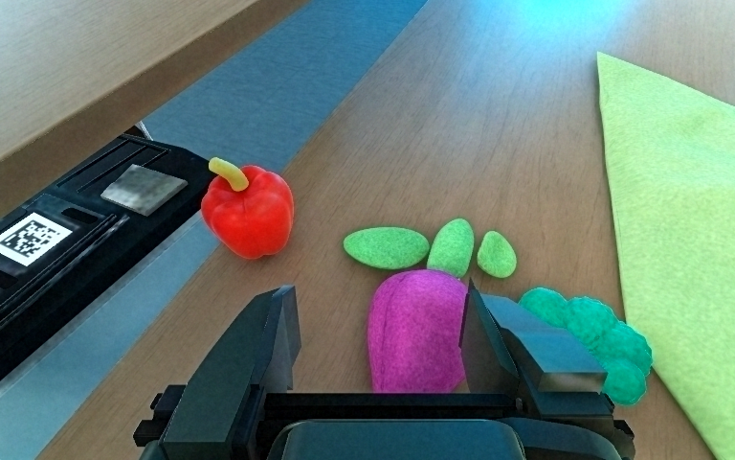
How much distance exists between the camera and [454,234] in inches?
7.84

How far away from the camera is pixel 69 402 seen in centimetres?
42.0

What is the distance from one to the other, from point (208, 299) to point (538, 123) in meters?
0.276

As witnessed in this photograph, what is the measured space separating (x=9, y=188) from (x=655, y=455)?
0.907ft

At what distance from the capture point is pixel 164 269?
18.13 inches

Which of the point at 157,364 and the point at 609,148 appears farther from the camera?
the point at 609,148

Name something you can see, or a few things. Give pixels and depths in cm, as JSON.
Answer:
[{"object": "red bell pepper toy", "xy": [242, 218], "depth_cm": 18.1}]

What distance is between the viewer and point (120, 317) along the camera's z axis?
1.420ft

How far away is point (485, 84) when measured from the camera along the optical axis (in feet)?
1.112

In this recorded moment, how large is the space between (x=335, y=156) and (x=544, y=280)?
6.55 inches

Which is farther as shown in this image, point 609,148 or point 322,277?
point 609,148

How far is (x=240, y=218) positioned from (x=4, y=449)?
16.83 inches

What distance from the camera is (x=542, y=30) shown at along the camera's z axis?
40.1cm

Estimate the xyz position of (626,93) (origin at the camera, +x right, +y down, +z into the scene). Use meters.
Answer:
(0.211, -0.111, 0.304)

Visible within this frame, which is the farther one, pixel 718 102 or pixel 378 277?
pixel 718 102

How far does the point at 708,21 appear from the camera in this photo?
404 millimetres

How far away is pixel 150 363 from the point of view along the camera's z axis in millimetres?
190

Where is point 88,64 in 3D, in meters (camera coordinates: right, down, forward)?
(-0.125, -0.074, 0.168)
